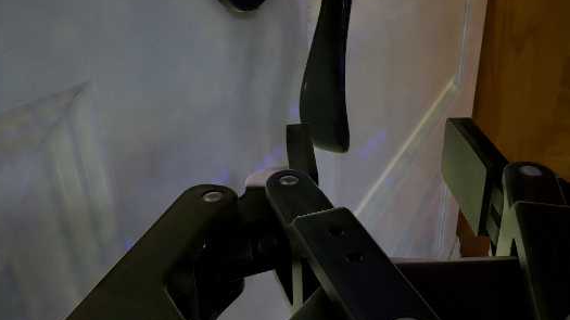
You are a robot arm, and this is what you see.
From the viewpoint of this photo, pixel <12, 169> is 16.6 cm away.
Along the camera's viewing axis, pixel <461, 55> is 88.1 cm out.
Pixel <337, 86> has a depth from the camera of 22.7 cm.
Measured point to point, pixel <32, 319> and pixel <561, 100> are 109.9 cm apart.
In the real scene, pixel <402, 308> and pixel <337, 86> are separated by 16.0 cm, point to point.
